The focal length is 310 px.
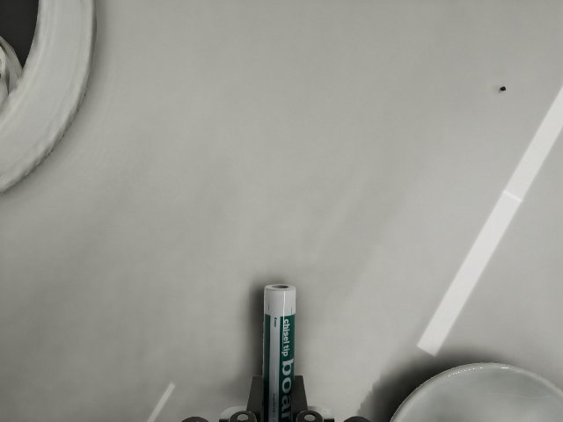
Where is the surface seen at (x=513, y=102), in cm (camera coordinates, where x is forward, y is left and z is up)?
(19.3, -14.4, 6.7)

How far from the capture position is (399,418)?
0.17 meters

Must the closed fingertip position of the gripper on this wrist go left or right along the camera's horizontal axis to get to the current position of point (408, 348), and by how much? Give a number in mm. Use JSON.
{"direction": "right", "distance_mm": 78}

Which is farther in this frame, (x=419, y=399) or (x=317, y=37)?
(x=317, y=37)

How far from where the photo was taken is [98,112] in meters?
0.19

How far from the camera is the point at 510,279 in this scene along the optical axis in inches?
7.37

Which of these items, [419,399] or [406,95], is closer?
[419,399]

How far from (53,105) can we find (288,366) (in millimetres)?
195

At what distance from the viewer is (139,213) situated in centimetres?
18.9

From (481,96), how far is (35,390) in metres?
0.32

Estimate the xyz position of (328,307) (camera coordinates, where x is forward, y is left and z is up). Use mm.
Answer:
(186, -28, -58)

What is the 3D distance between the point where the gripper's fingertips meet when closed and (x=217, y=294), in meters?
0.07

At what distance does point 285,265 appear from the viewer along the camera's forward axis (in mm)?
188

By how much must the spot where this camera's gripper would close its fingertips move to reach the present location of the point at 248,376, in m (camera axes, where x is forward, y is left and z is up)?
(0.008, 0.018, 0.006)

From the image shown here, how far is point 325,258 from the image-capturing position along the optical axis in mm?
188

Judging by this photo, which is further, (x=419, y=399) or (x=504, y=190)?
(x=504, y=190)

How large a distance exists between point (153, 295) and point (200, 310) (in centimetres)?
3.0

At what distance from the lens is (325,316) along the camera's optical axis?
0.611ft

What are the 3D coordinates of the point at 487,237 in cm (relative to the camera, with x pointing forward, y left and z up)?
(18.9, -12.5, -1.6)

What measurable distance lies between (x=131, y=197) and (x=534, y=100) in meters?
0.26

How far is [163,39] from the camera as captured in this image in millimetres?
195

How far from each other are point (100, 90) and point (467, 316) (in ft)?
0.86

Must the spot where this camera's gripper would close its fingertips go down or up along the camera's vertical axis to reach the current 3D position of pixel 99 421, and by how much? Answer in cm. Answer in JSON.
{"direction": "down", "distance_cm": 2.0}

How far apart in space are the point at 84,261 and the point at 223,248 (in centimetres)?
8.4

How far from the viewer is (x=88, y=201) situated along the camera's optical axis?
0.19m
